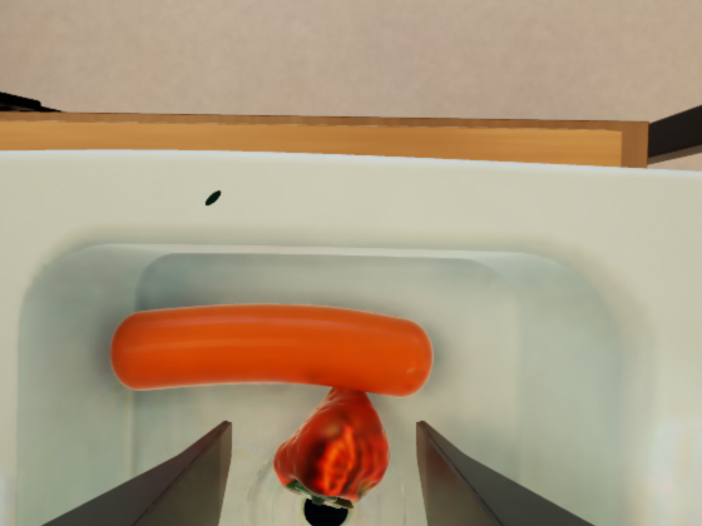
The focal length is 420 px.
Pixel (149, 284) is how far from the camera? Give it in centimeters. 16.0
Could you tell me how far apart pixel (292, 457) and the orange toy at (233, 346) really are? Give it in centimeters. 4.0
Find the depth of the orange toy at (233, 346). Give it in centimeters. 13.5
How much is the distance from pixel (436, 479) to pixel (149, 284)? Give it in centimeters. 12.1
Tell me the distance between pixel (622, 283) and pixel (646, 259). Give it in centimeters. 0.8
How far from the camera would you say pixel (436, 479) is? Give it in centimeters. 11.3
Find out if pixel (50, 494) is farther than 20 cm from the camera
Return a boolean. false
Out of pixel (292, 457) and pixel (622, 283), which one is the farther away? pixel (292, 457)
